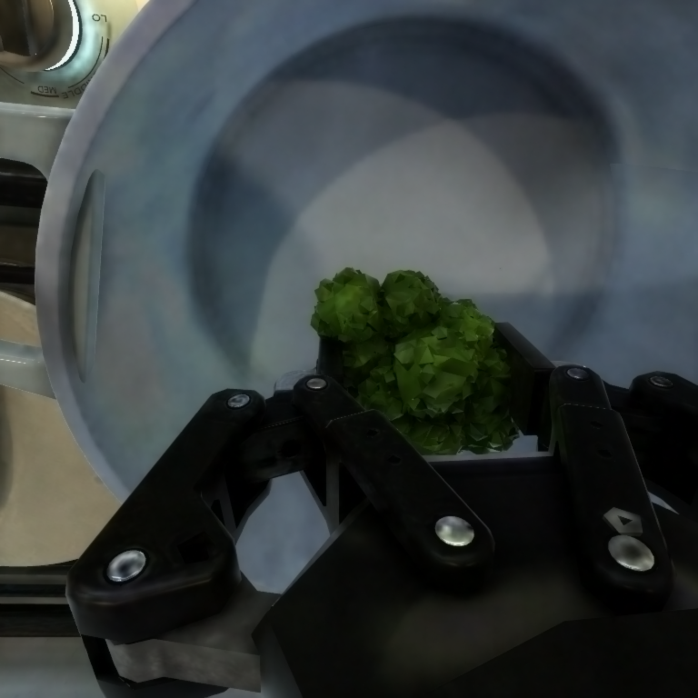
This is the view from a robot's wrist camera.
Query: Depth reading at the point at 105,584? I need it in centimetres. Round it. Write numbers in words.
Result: seven centimetres
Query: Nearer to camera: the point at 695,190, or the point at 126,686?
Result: the point at 126,686
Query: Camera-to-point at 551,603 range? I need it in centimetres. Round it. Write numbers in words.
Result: seven centimetres
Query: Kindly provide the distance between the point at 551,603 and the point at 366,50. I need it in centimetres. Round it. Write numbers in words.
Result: twenty centimetres
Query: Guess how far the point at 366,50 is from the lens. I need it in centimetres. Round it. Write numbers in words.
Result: nineteen centimetres
